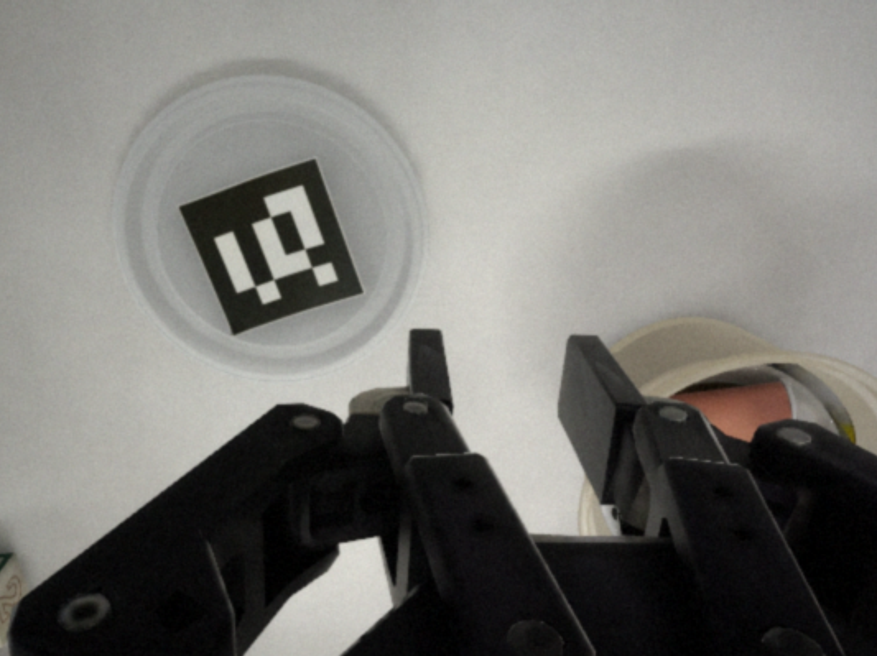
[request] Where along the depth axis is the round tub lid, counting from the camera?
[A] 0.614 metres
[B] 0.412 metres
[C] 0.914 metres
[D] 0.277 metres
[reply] D
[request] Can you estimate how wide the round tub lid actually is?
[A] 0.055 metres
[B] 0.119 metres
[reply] B
